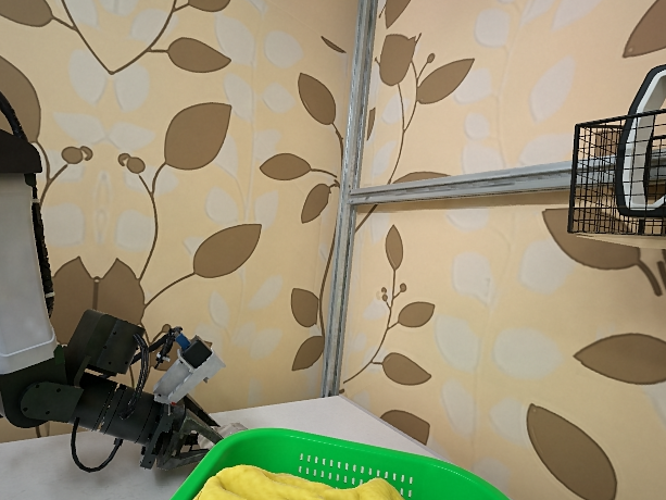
Input: Depth to pixel (429, 273), please.
Output: 67.7cm
Input: Depth to pixel (475, 416), please.
Output: 59.1cm
Input: Depth to pixel (538, 470), please.
Output: 52.0cm
Input: Depth to pixel (220, 172), please.
Output: 68.1cm
